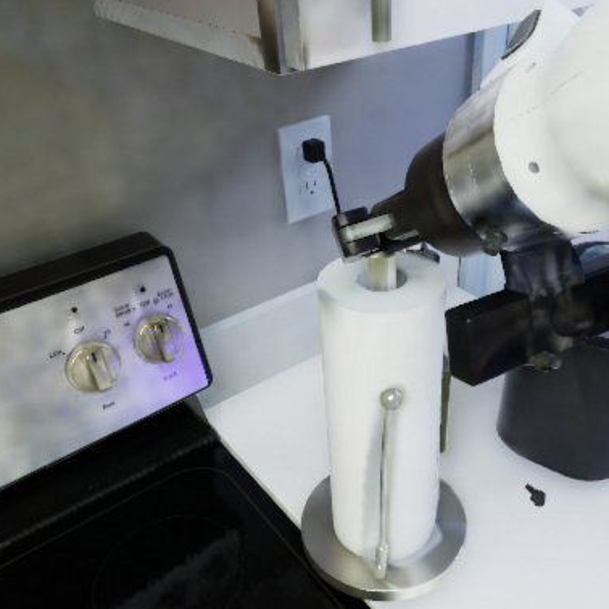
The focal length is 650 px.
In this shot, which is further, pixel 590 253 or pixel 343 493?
pixel 590 253

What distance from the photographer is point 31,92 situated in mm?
633

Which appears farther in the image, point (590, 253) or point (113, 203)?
point (590, 253)

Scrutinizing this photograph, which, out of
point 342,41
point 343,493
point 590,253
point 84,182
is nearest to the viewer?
point 342,41

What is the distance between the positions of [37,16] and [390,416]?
18.44 inches

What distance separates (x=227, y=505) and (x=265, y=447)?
9.6 centimetres

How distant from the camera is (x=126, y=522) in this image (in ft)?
2.379

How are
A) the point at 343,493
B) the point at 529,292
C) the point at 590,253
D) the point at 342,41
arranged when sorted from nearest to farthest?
1. the point at 529,292
2. the point at 342,41
3. the point at 343,493
4. the point at 590,253

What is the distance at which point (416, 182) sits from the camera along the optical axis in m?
0.367

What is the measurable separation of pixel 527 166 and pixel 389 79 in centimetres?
63.4

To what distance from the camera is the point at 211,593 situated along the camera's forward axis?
2.104 ft

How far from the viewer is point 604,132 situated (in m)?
0.230

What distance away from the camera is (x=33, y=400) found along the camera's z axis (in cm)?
62.1

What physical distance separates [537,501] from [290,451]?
449 millimetres

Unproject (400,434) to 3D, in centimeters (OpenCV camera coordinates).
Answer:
(8.0, 10.8, 53.5)

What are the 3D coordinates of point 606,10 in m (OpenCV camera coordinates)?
(0.108, -0.105, 0.231)

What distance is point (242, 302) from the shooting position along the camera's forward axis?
0.874 metres

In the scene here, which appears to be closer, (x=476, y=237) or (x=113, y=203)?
(x=476, y=237)

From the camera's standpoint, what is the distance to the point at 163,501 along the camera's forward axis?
745mm

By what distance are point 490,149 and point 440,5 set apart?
0.190 metres

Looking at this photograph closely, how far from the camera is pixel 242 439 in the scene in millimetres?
823

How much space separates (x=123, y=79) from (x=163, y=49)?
52mm

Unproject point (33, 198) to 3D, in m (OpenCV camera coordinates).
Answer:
(-0.266, -0.103, 0.671)
